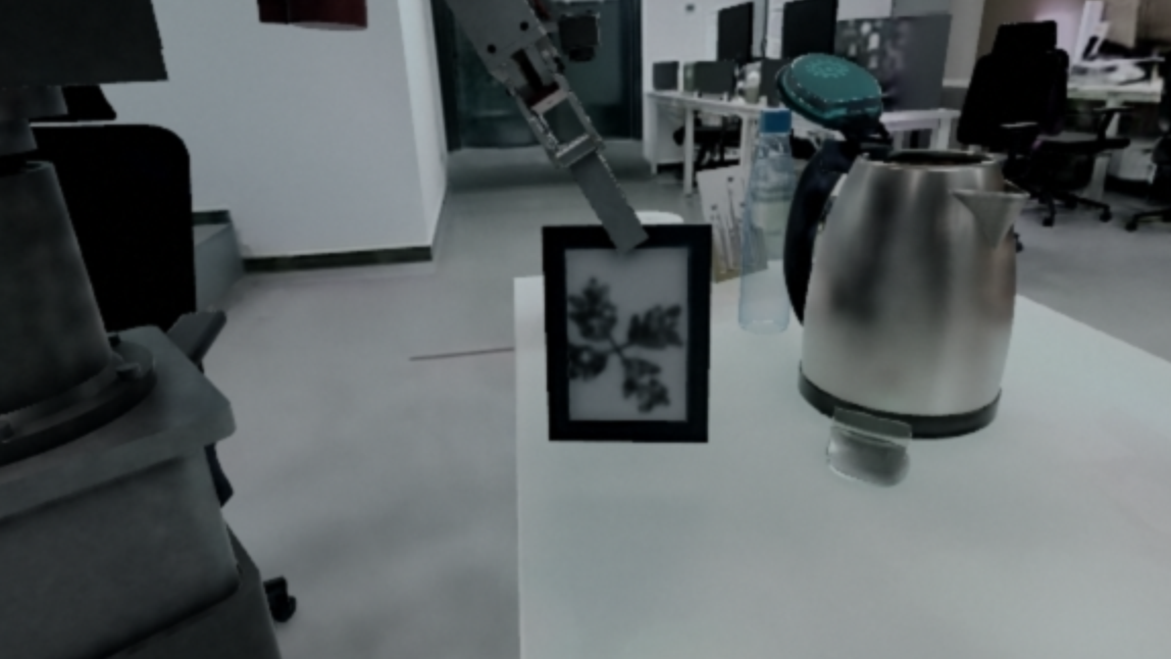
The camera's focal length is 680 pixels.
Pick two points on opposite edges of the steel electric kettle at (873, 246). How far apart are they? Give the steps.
Actual size ≈ 20.2 cm
Edge pixels: (783, 250), (1015, 240)
Apparent size = sqrt((1015 - 783)^2 + (250 - 240)^2) = 232 px
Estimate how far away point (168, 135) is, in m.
1.278
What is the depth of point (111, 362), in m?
0.345
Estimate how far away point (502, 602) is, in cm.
143.5
